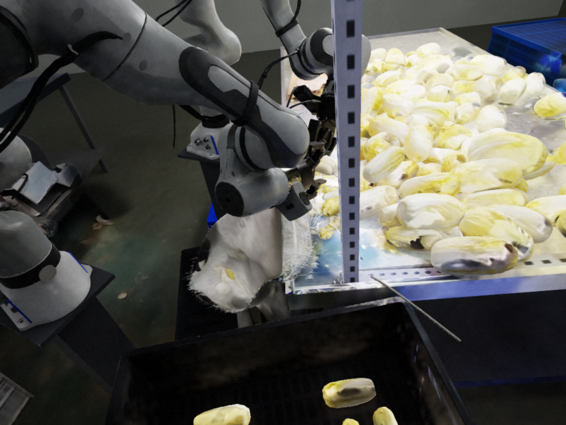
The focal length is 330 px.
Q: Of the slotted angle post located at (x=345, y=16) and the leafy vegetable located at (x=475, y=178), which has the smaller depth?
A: the slotted angle post
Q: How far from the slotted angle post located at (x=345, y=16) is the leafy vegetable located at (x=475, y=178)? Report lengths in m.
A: 0.611 m
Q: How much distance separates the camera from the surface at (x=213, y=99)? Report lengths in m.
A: 0.457 m
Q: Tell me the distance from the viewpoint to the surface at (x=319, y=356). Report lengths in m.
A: 0.772 m
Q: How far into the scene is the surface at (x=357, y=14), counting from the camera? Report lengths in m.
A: 0.380 m
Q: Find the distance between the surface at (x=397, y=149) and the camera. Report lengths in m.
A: 0.919 m
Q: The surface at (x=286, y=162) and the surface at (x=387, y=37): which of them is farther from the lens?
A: the surface at (x=387, y=37)
